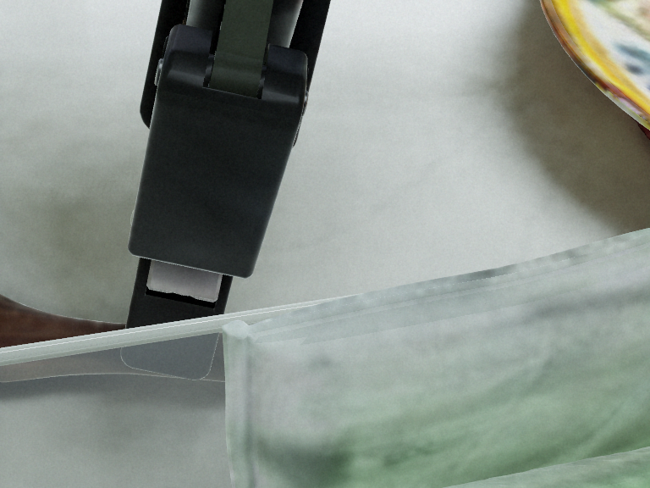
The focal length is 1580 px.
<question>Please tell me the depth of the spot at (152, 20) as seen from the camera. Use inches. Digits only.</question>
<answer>21.7</answer>
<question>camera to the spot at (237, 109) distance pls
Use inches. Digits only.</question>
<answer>11.5</answer>
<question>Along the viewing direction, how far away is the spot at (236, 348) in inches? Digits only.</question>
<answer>11.8</answer>
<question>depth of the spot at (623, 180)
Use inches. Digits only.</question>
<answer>19.6</answer>
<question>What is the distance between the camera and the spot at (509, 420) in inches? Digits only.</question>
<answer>13.1</answer>
